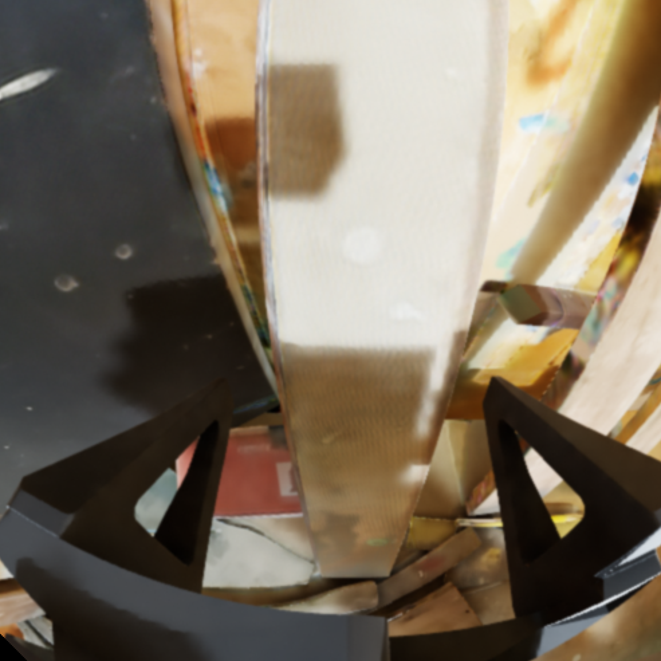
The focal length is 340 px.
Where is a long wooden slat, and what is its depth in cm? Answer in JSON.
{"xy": [423, 63], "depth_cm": 6.6}
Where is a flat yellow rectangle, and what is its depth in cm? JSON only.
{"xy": [427, 538], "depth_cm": 25.0}
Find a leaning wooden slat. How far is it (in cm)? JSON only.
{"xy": [637, 318], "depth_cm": 12.8}
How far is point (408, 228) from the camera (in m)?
0.085
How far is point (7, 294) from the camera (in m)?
0.090
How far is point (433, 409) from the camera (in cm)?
11.7
